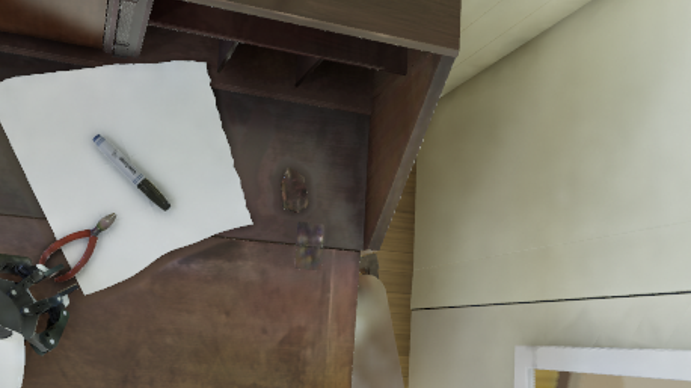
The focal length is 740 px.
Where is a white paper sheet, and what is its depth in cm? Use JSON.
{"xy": [186, 129], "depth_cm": 106.7}
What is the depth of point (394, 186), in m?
1.065
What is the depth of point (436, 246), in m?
1.938
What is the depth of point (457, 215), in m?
1.841
